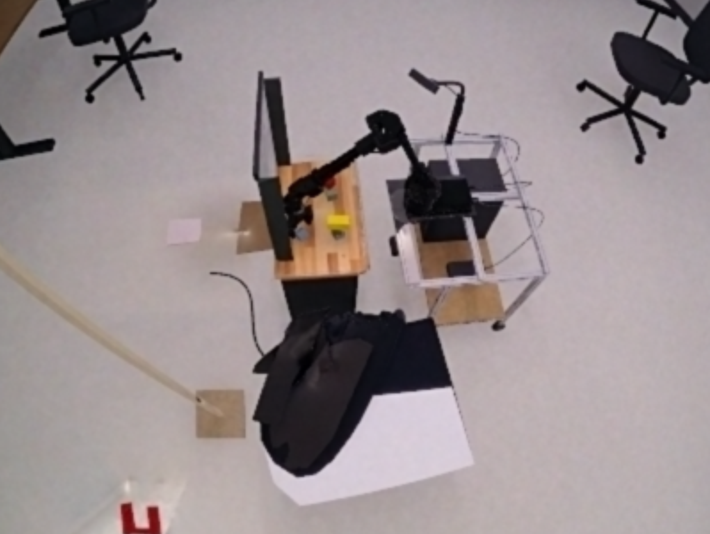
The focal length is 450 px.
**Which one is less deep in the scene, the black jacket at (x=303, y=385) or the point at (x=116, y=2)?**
the black jacket at (x=303, y=385)

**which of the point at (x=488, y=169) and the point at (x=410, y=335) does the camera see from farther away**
the point at (x=488, y=169)

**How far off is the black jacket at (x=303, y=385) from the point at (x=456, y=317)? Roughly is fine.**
69 centimeters

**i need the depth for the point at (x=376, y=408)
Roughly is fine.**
110 centimeters

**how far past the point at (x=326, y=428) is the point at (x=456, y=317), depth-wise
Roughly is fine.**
52 centimeters

